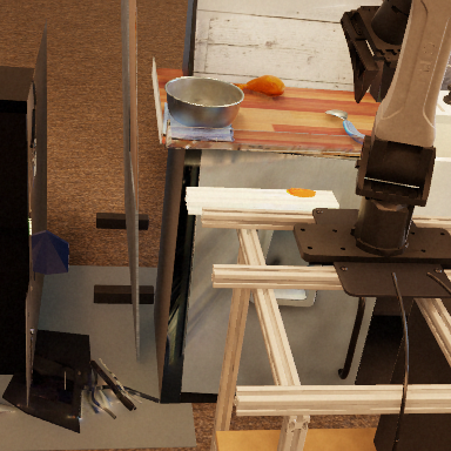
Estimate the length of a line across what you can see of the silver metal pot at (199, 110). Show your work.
Real size ≈ 10.8 cm
Opposite edges: (166, 102), (241, 102)
Apparent size = 241 - 166 = 75 px
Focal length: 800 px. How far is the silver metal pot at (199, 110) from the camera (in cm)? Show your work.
Distance from the camera = focal length · real size / apparent size = 800 · 10.8 / 75 = 115.2 cm
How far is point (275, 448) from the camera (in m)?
1.13
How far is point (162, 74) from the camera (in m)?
1.35
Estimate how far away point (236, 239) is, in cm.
125.2
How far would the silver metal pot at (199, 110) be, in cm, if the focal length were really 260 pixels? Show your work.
Distance from the camera = focal length · real size / apparent size = 260 · 10.8 / 75 = 37.4 cm
